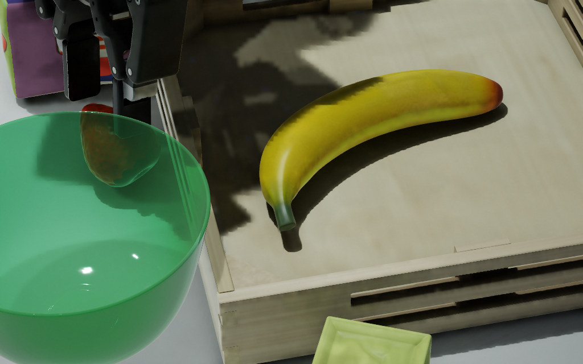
1. What's the camera depth reading for the yellow banana at 379,112?
1) 0.591 m
2) 0.952 m
2) 0.952 m
2. how far the spot at pixel 430,260 from the yellow banana at 379,112
1) 0.073 m
2) 0.284 m
3) 0.144 m
3) 0.144 m
3. What's the camera's distance to the spot at pixel 476,234?
1) 0.918 m
2) 0.443 m
3) 0.213 m
1) 0.918 m
4. How far from the camera would you say the spot at pixel 495,240 is?
1) 0.847 m
2) 1.482 m
1) 0.847 m
5. Compute the norm of the vector from the spot at pixel 512,207 to the spot at pixel 476,234.
1) 0.057 m
2) 0.018 m
3) 0.032 m
3) 0.032 m
6. Can you tell how far the spot at pixel 170,8 is from the camera?
1) 0.364 m
2) 0.555 m
3) 0.847 m
3) 0.847 m
7. Let me know the depth of the spot at pixel 69,13.
1) 1.892 m
2) 0.919 m
2) 0.919 m
